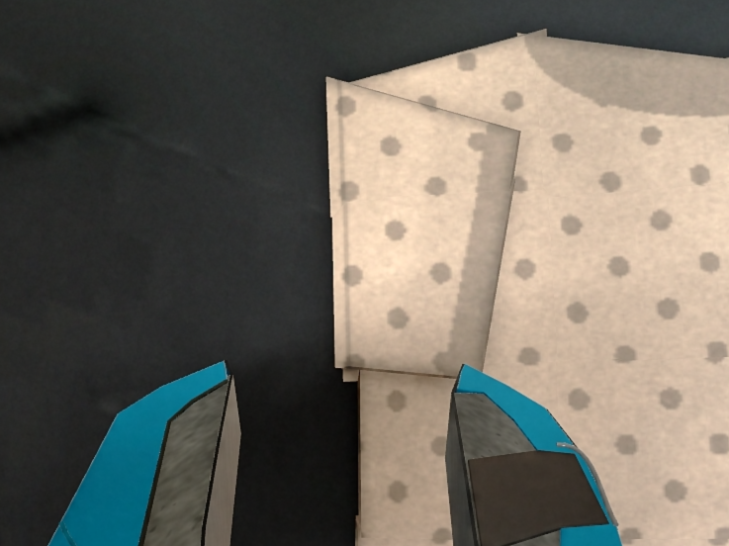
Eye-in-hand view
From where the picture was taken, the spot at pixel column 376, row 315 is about 27.8cm away.
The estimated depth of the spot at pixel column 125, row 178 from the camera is 29.8cm.
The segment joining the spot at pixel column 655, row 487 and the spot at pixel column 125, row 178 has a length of 25.4cm.
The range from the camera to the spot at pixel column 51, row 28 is 30.6cm.
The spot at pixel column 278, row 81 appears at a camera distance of 29.7cm.
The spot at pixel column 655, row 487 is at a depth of 26.9cm.
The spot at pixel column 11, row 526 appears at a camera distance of 28.8cm.
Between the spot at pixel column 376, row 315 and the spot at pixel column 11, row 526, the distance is 17.8cm.
